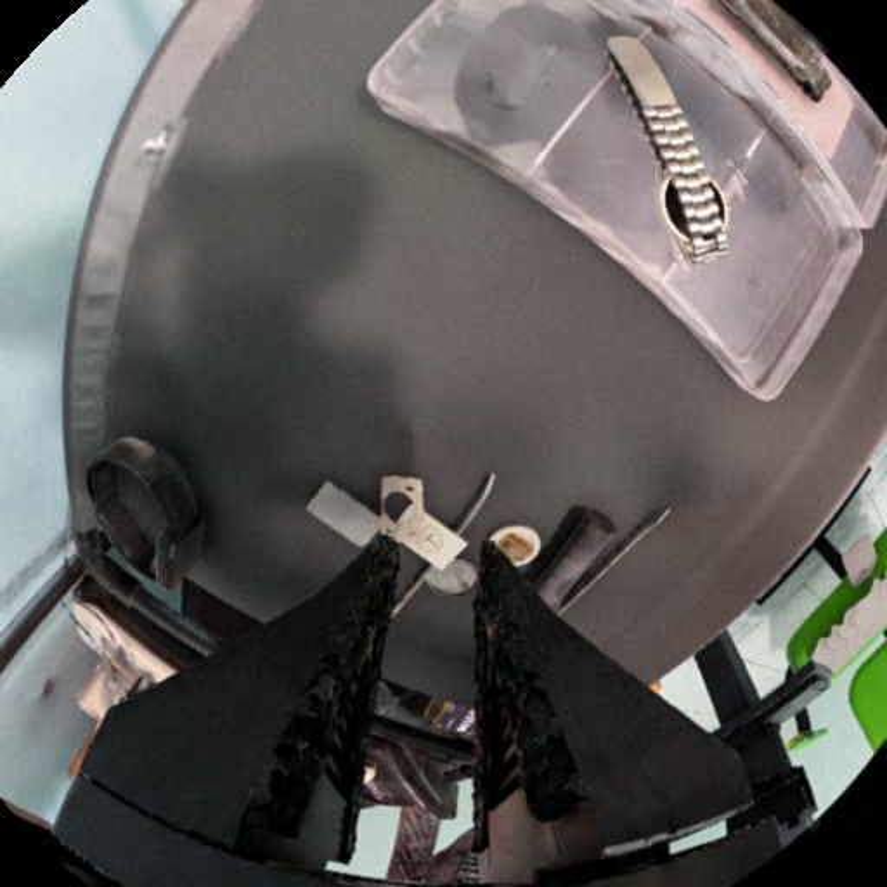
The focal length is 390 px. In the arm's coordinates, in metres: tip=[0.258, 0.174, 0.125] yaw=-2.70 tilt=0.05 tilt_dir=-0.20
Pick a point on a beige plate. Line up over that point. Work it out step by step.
Beige plate: at (402, 536)
Spot straight below the gripper: (450, 462)
Error right in the picture ~ -0.016 m
Error up in the picture ~ -0.033 m
Picture right, in the arm's axes = (cos(yaw), sin(yaw)) = (cos(-2.70), sin(-2.70)) = (-0.904, -0.427)
Picture up, in the arm's axes = (-sin(yaw), cos(yaw)) = (0.427, -0.904)
Move = error right * picture right + error up * picture up = -0.016 * (-0.904, -0.427) + (-0.033) * (0.427, -0.904) = (0.000, 0.037) m
Target = tip + move = (0.258, 0.174) + (0.000, 0.037) = (0.258, 0.211) m
Distance to move = sqrt(0.000**2 + 0.037**2) = 0.037 m
Lined up before moving (within 0.02 m)? 0.037 >= 0.02, so no
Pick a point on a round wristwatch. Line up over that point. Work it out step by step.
Round wristwatch: at (648, 94)
Spot straight below the gripper: (450, 462)
Error right in the picture ~ 0.052 m
Error up in the picture ~ 0.137 m
Picture right, in the arm's axes = (cos(yaw), sin(yaw)) = (cos(-2.70), sin(-2.70)) = (-0.904, -0.427)
Picture up, in the arm's axes = (-sin(yaw), cos(yaw)) = (0.427, -0.904)
Move = error right * picture right + error up * picture up = 0.052 * (-0.904, -0.427) + 0.137 * (0.427, -0.904) = (0.011, -0.146) m
Target = tip + move = (0.258, 0.174) + (0.011, -0.146) = (0.269, 0.028) m
Distance to move = sqrt(0.011**2 + (-0.146)**2) = 0.146 m
Lined up before moving (within 0.02 m)? 0.146 >= 0.02, so no
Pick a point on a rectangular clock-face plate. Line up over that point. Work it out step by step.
Rectangular clock-face plate: at (440, 551)
Spot straight below the gripper: (450, 462)
Error right in the picture ~ 0.000 m
Error up in the picture ~ -0.038 m
Picture right, in the arm's axes = (cos(yaw), sin(yaw)) = (cos(-2.70), sin(-2.70)) = (-0.904, -0.427)
Picture up, in the arm's axes = (-sin(yaw), cos(yaw)) = (0.427, -0.904)
Move = error right * picture right + error up * picture up = 0.000 * (-0.904, -0.427) + (-0.038) * (0.427, -0.904) = (-0.016, 0.034) m
Target = tip + move = (0.258, 0.174) + (-0.016, 0.034) = (0.242, 0.208) m
Distance to move = sqrt((-0.016)**2 + 0.034**2) = 0.038 m
Lined up before moving (within 0.02 m)? 0.038 >= 0.02, so no
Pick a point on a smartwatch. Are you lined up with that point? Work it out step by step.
Smartwatch: at (165, 484)
Spot straight below the gripper: (450, 462)
Error right in the picture ~ -0.122 m
Error up in the picture ~ -0.017 m
Picture right, in the arm's axes = (cos(yaw), sin(yaw)) = (cos(-2.70), sin(-2.70)) = (-0.904, -0.427)
Picture up, in the arm's axes = (-sin(yaw), cos(yaw)) = (0.427, -0.904)
Move = error right * picture right + error up * picture up = -0.122 * (-0.904, -0.427) + (-0.017) * (0.427, -0.904) = (0.103, 0.067) m
Target = tip + move = (0.258, 0.174) + (0.103, 0.067) = (0.361, 0.241) m
Distance to move = sqrt(0.103**2 + 0.067**2) = 0.123 m
Lined up (within 0.02 m)? 0.123 >= 0.02, so no
